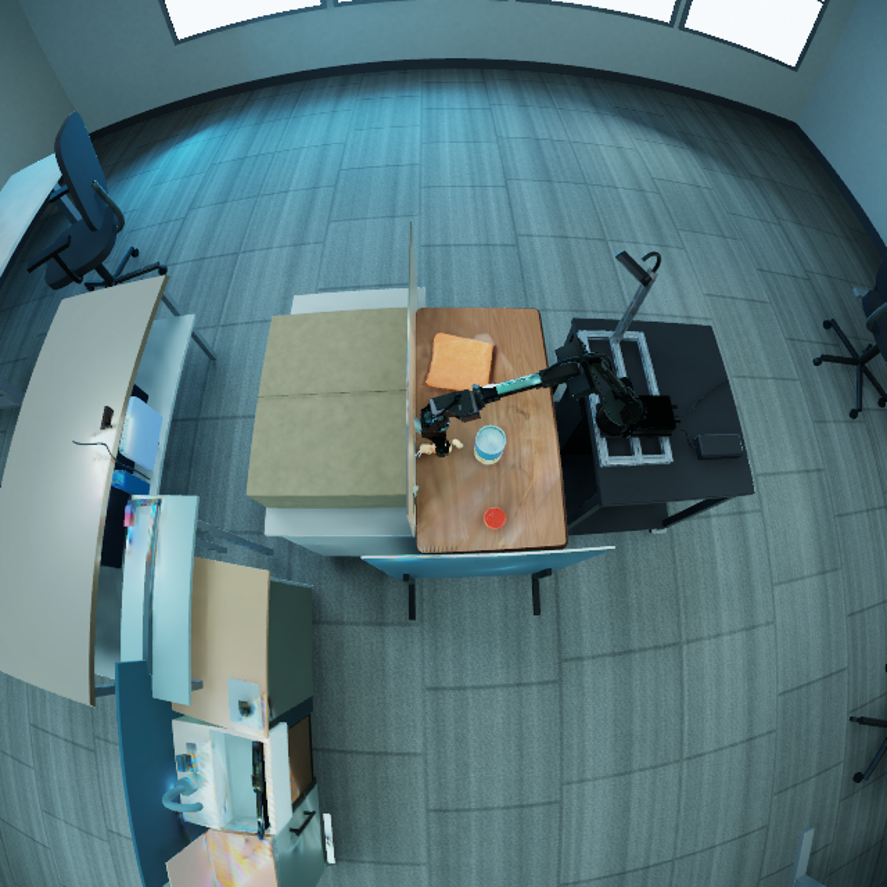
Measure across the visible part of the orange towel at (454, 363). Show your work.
Actual size ≈ 14.6 cm
Opposite edges: (432, 359), (490, 370)
Apparent size = √((490 − 432)² + (370 − 359)²) = 59 px
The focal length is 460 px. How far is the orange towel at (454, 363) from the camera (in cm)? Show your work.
Depth = focal length × actual size / apparent size = 460 × 14.6 / 59 = 113.8 cm
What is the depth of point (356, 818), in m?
1.290
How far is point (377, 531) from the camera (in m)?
1.099
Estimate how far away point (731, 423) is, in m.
1.101
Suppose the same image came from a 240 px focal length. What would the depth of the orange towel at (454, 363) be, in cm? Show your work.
Depth = focal length × actual size / apparent size = 240 × 14.6 / 59 = 59.4 cm
